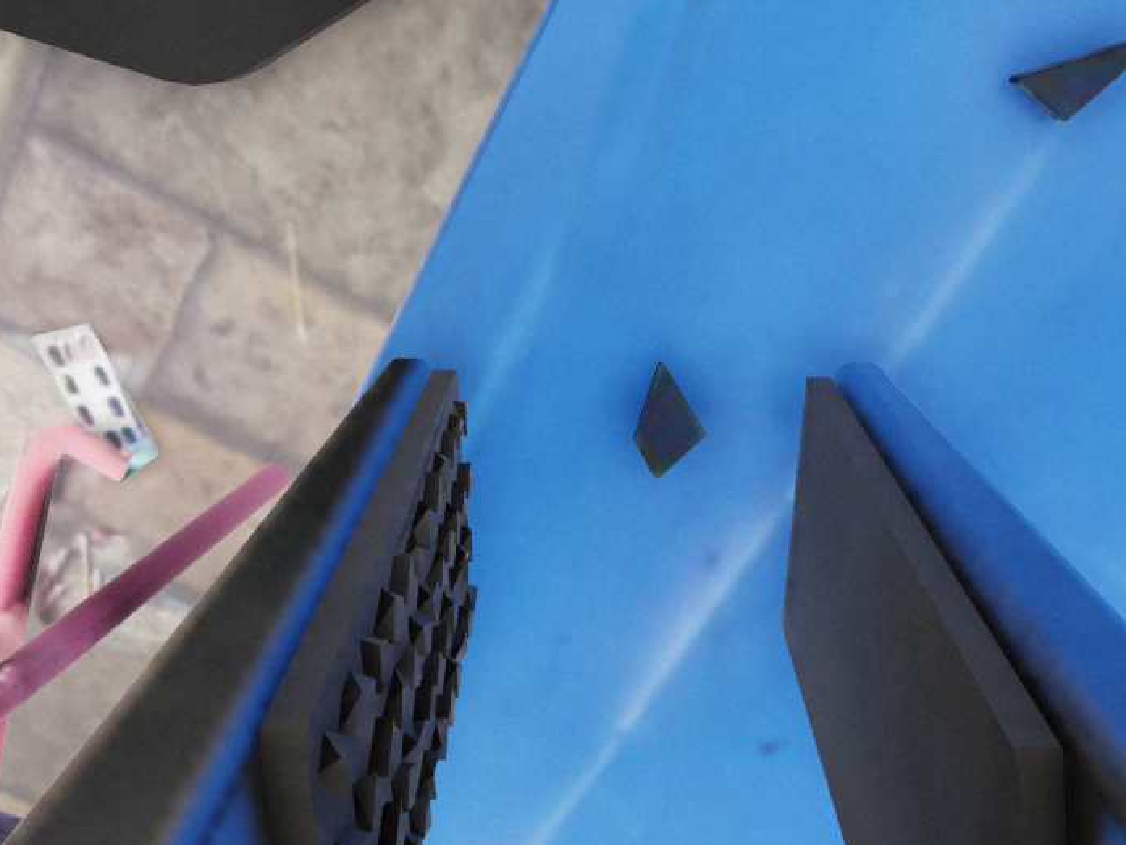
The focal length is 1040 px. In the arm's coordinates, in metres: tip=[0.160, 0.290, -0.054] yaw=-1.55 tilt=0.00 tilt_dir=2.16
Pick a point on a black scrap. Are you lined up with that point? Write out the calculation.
Black scrap: pixel (679, 424)
Where the gripper would land: (625, 423)
Error right in the image ≈ 0.006 m
Error up in the image ≈ 0.001 m
Image right, in the arm's axes = (cos(yaw), sin(yaw)) = (cos(-1.55), sin(-1.55)) = (0.021, -1.000)
Image up, in the arm's axes = (-sin(yaw), cos(yaw)) = (1.000, 0.021)
Move = error right * image right + error up * image up = 0.006 * (0.021, -1.000) + 0.001 * (1.000, 0.021) = (0.001, -0.006) m
Goal = tip + move = (0.160, 0.290) + (0.001, -0.006) = (0.161, 0.284) m
Length of the move = sqrt(0.001^2 + (-0.006)^2) = 0.006 m
Lined up (within 0.02 m)? 0.006 < 0.02, so yes
